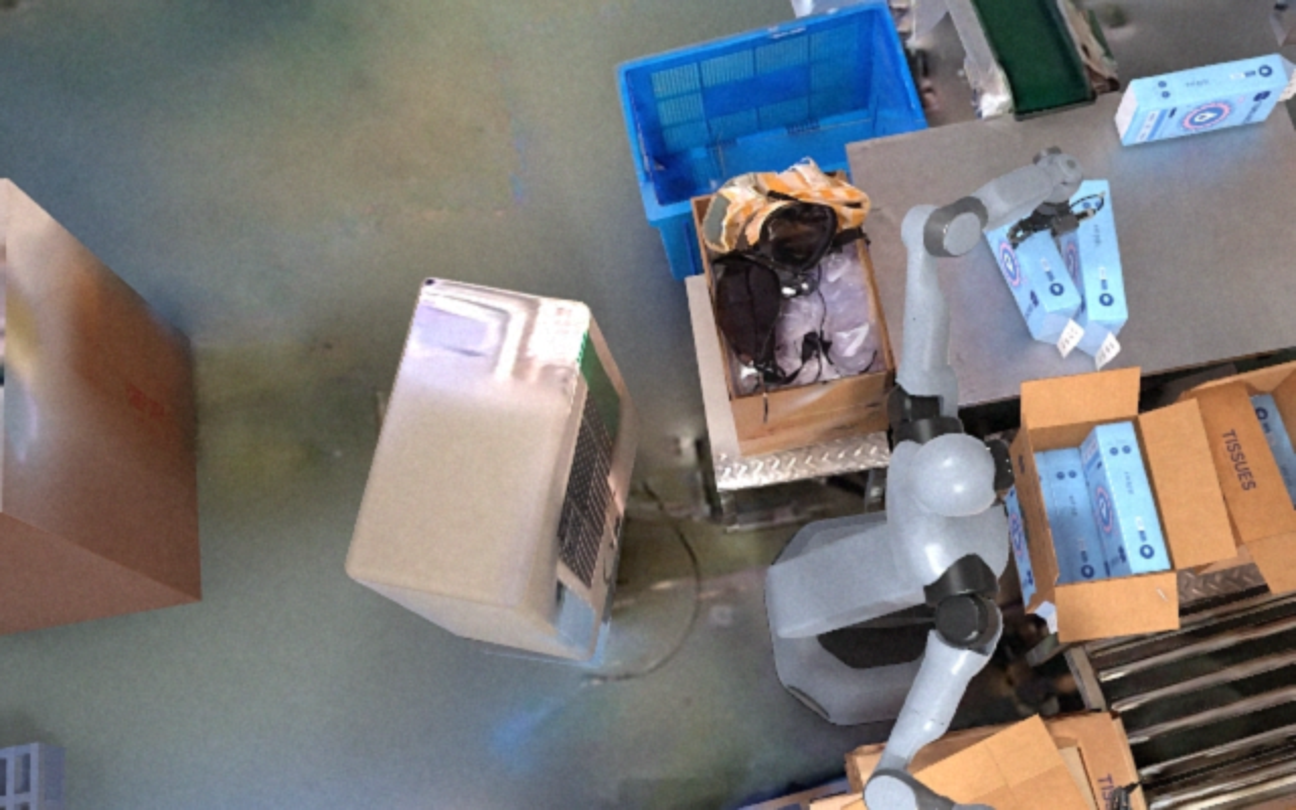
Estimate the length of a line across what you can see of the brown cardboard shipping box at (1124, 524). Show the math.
True size ≈ 56.6 cm
Opposite edges: (1106, 370), (1137, 633)
Size in the image = √((1137 − 1106)² + (633 − 370)²) = 265 px
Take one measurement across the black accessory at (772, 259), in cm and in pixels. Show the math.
True size ≈ 35.6 cm
Opposite edges: (719, 325), (820, 202)
Size in the image = √((820 − 719)² + (325 − 202)²) = 159 px
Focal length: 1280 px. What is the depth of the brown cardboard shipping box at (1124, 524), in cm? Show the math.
Distance = focal length × true size / size in the image = 1280 × 56.6 / 265 = 273.4 cm
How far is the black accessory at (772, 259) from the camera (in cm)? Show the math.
Distance = focal length × true size / size in the image = 1280 × 35.6 / 159 = 286.6 cm
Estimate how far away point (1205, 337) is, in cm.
287.9
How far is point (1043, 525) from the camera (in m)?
2.702
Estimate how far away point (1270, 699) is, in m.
2.912
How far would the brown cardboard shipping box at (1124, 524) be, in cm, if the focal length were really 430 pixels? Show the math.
Distance = focal length × true size / size in the image = 430 × 56.6 / 265 = 91.8 cm
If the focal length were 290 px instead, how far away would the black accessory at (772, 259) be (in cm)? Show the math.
Distance = focal length × true size / size in the image = 290 × 35.6 / 159 = 64.9 cm
